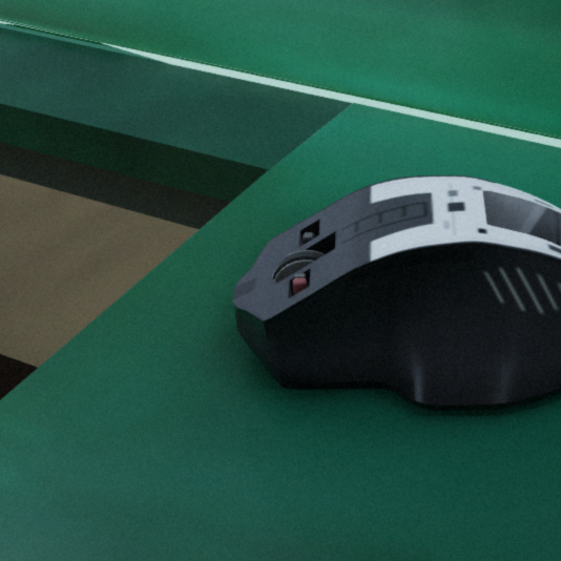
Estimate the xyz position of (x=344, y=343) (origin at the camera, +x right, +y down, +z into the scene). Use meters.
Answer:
(0.018, 0.018, 0.504)

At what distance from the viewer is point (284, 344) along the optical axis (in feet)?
1.65

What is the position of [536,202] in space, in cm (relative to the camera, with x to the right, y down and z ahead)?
(7.5, -2.3, 51.7)

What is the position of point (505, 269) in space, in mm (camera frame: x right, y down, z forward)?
(63, -3, 488)

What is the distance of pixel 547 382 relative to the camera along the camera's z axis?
19.47 inches

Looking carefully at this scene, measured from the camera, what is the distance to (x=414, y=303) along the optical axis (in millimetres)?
497

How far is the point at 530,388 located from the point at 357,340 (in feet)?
0.17

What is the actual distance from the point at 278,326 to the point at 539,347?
0.241 ft

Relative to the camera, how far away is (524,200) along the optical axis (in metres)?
0.52

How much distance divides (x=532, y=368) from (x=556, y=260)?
3.1 cm

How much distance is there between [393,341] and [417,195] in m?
0.04

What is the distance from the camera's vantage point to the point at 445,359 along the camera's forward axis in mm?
496

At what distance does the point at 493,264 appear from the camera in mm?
487

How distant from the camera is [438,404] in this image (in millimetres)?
494

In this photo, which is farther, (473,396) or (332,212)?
(332,212)

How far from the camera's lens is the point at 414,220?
498mm

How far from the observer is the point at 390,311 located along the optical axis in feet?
1.64

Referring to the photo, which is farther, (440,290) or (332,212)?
(332,212)

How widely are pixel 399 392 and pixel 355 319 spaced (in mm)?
24
